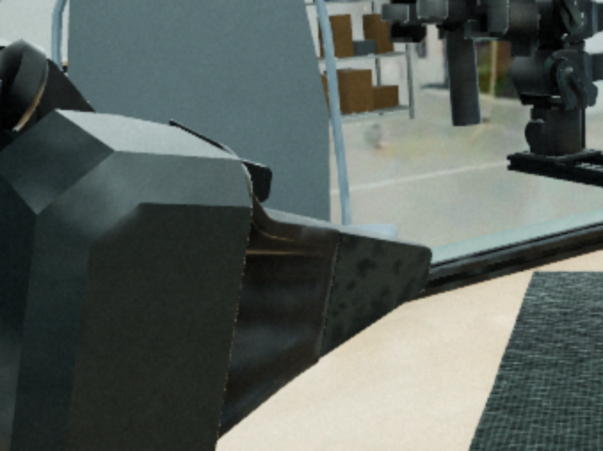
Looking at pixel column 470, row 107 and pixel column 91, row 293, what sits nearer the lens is pixel column 91, row 293.
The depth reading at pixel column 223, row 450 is 48.8 centimetres.
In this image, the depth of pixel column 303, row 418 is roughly 51.5 centimetres.
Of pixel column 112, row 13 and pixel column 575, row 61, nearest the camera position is pixel column 575, row 61.
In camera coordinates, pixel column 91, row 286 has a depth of 11.9 centimetres.
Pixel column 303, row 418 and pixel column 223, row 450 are 5.1 centimetres apart.
